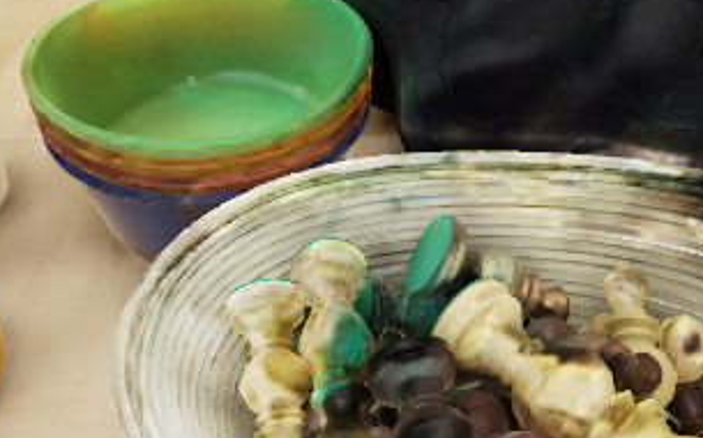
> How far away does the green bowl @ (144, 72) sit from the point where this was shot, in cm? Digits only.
29.0
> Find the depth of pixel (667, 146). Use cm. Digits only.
21.3
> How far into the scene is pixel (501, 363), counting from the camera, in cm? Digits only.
18.0
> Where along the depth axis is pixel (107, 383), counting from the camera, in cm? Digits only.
21.1
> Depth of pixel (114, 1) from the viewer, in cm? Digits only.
27.1
